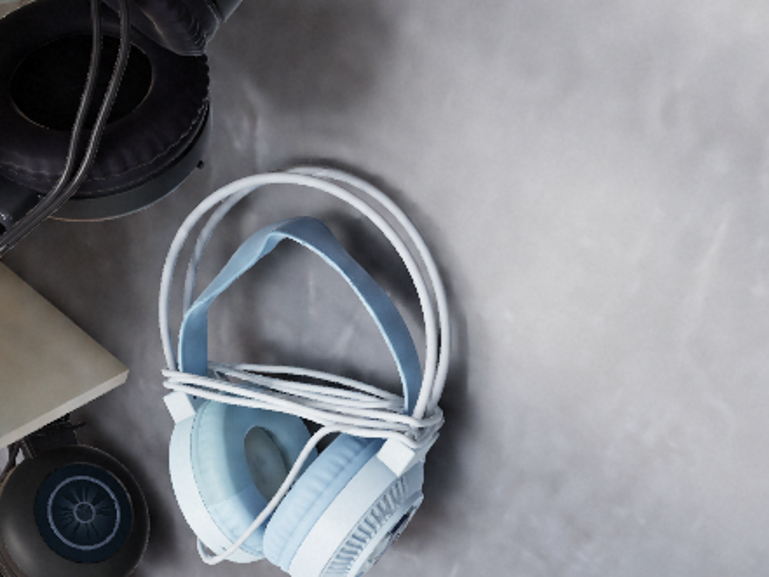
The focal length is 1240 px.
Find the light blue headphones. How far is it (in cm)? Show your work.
Pixel: (269, 466)
Opposite edges: (167, 387), (447, 370)
Span in pixels = √((447 - 167)² + (387 - 370)²) = 281 px
Physical span ≈ 16.0 cm
Depth = focal length × physical span / span in pixels = 1240 × 16.0 / 281 = 70.6 cm
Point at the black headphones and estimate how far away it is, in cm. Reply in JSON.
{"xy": [25, 536], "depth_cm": 80.5}
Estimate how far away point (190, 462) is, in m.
0.69
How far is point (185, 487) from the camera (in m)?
0.69
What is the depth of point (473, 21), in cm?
58.8
